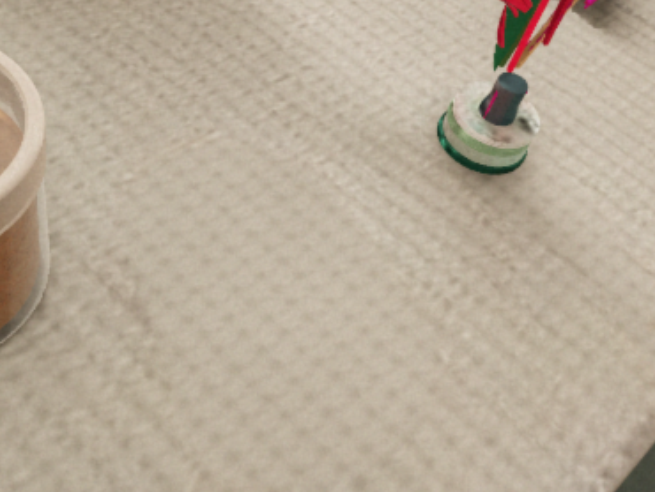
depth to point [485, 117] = 357 mm.
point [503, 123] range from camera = 356 mm.
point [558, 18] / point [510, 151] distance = 59 mm.
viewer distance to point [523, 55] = 340 mm.
